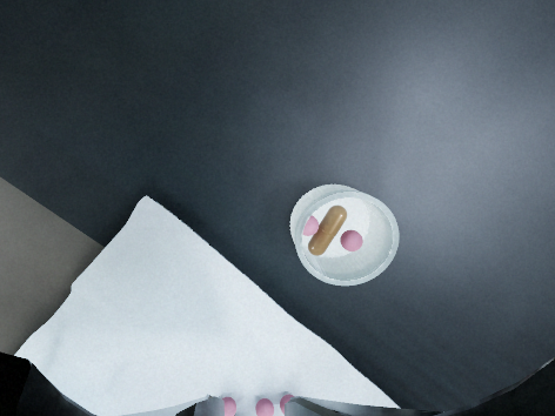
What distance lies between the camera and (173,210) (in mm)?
113

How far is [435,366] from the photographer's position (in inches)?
5.40

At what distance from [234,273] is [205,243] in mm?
17

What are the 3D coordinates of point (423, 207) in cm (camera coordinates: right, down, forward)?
(5.4, 0.0, 12.1)

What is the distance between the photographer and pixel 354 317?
12.9 centimetres

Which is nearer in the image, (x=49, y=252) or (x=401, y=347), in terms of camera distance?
(x=49, y=252)

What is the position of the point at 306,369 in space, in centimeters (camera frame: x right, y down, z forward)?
(1.1, 6.8, 13.0)

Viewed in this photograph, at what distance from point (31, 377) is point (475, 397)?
0.580 feet

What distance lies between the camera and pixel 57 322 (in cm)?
11.7

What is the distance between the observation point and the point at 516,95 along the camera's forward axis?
11.4 centimetres

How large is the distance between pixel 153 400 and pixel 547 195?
17.9 cm

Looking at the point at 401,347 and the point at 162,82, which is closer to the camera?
the point at 162,82

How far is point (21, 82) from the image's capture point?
0.320 ft

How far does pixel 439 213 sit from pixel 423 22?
68mm

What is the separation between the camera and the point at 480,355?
0.137 metres

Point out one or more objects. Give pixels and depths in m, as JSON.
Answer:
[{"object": "capsule", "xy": [318, 243], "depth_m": 0.111}]

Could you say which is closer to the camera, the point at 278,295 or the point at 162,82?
the point at 162,82

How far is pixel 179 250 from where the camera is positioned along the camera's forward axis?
11.4 cm
